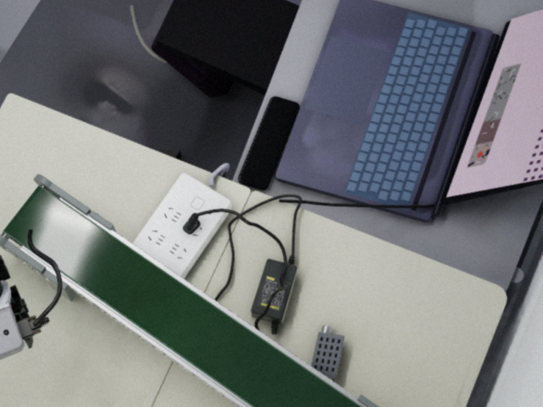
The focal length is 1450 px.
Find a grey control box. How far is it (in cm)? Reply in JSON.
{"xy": [325, 347], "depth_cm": 194.3}
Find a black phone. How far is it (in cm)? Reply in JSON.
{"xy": [278, 115], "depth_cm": 220.0}
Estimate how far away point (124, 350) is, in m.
1.998
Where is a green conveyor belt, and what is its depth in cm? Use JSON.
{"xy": [176, 323], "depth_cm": 193.8}
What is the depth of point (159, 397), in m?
1.974
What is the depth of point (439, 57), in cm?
219.8
